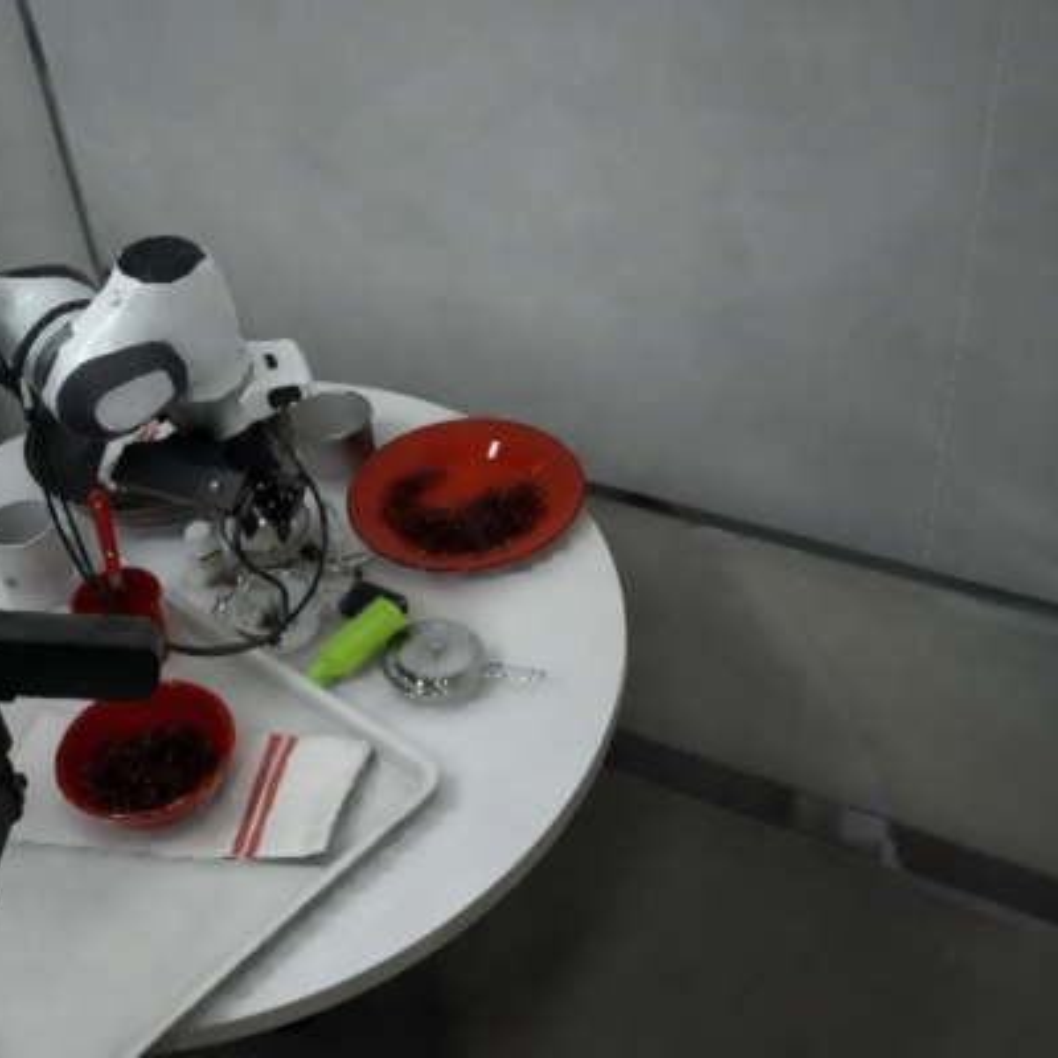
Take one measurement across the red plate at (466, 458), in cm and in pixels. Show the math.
Actual size ≈ 25.9 cm
Edges: (346, 495), (583, 495)
Size in pixels = 583 - 346 = 237 px
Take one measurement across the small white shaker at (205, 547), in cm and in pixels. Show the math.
Actual size ≈ 7.7 cm
Edges: (200, 521), (213, 589)
Size in pixels = √((213 - 200)² + (589 - 521)²) = 69 px
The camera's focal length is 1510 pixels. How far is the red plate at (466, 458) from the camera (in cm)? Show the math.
Depth = focal length · actual size / size in pixels = 1510 · 25.9 / 237 = 165.0 cm
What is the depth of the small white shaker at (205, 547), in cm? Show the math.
Depth = focal length · actual size / size in pixels = 1510 · 7.7 / 69 = 168.5 cm
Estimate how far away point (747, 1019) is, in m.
1.940
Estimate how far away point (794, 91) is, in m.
1.441
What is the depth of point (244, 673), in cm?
148.9
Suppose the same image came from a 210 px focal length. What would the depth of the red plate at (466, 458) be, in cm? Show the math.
Depth = focal length · actual size / size in pixels = 210 · 25.9 / 237 = 22.9 cm
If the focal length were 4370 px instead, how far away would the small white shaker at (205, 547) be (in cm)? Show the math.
Depth = focal length · actual size / size in pixels = 4370 · 7.7 / 69 = 487.7 cm
